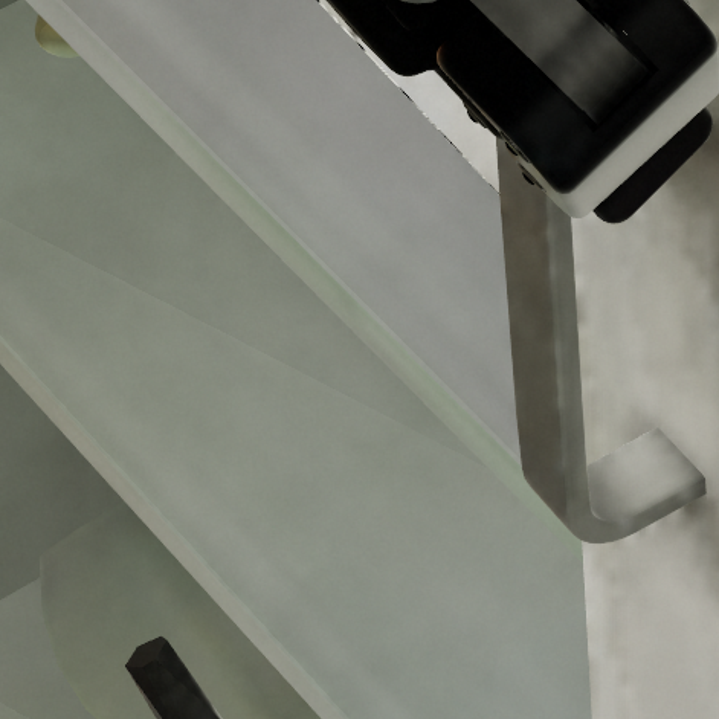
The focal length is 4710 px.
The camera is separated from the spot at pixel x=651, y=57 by 56.8 cm.
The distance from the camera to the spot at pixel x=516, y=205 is 68.5 cm.
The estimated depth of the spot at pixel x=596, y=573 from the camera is 80.2 cm.
